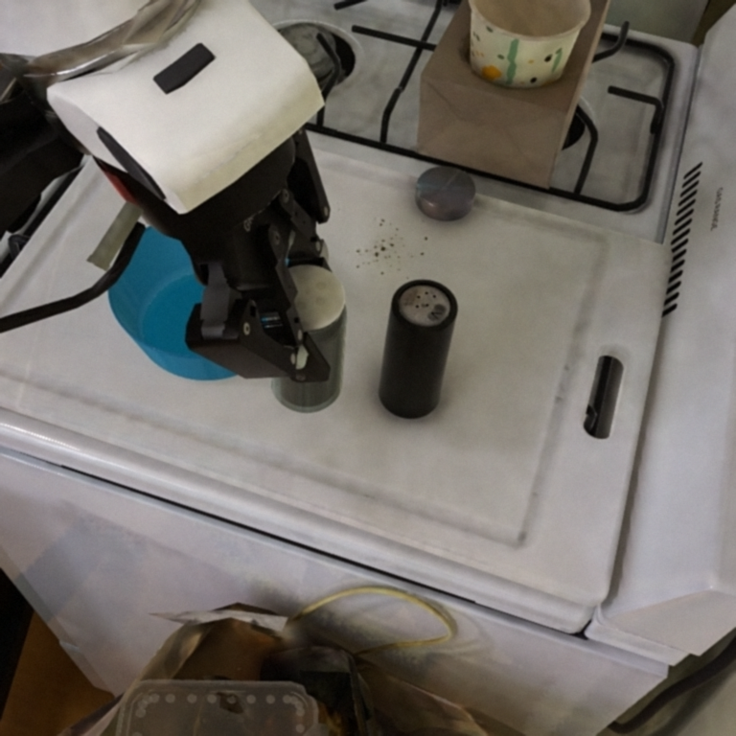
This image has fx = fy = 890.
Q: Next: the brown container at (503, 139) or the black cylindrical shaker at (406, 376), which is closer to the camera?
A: The black cylindrical shaker.
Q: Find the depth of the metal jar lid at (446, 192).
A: 0.665 meters.
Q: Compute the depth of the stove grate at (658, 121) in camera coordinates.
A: 0.795 meters.
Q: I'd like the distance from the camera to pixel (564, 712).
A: 0.681 meters.
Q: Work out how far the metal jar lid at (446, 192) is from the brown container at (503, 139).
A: 0.068 meters.
